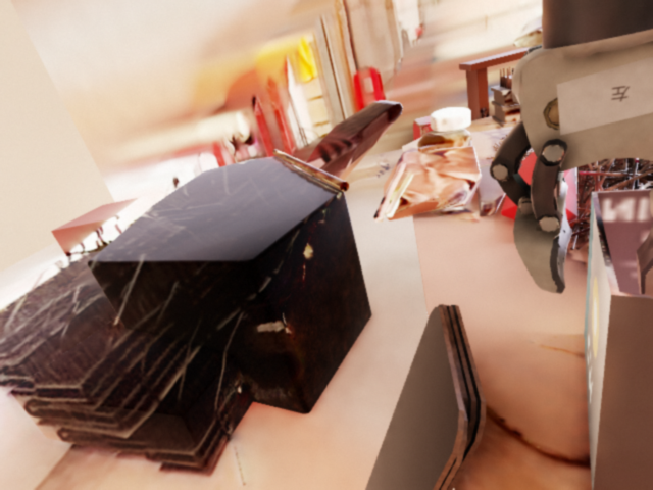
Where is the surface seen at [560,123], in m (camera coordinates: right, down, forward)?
(0.097, -0.051, 0.148)

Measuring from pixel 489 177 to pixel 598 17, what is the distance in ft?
1.509

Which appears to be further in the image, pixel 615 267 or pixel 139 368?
pixel 139 368

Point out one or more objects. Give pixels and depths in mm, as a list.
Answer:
- leaning dark board (422, 457): 200 mm
- black glossy box (223, 303): 812 mm

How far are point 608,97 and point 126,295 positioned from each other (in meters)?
1.093

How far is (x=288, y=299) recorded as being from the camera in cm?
81.0

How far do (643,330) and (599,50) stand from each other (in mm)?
102

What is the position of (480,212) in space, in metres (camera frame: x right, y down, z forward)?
(0.205, -0.043, 0.473)

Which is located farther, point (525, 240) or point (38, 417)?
point (38, 417)

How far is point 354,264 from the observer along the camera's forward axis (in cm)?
107.5

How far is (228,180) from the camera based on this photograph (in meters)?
1.534

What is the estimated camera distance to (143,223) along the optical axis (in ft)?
4.035

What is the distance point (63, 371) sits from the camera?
3.091 ft

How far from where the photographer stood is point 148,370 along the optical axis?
0.893 meters

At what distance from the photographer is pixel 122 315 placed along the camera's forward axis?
41.39 inches

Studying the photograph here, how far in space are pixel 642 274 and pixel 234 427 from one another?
0.949m

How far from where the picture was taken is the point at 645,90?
13.0 cm

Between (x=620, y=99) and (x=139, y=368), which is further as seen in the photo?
(x=139, y=368)
